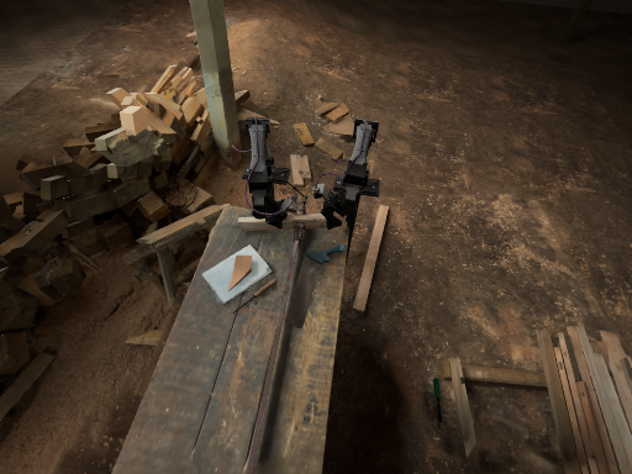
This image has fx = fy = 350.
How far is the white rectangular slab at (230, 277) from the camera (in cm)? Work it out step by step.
True size ≈ 23.4 cm
Endpoints: (212, 289), (261, 257)
Size in the image = sqrt((261 - 212)^2 + (289 - 257)^2) = 59 px
Depth = focal length * true size / size in the image = 350 * 23.4 / 59 = 138.8 cm
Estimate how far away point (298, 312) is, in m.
1.330
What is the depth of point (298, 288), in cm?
139.2
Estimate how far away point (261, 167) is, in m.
1.307
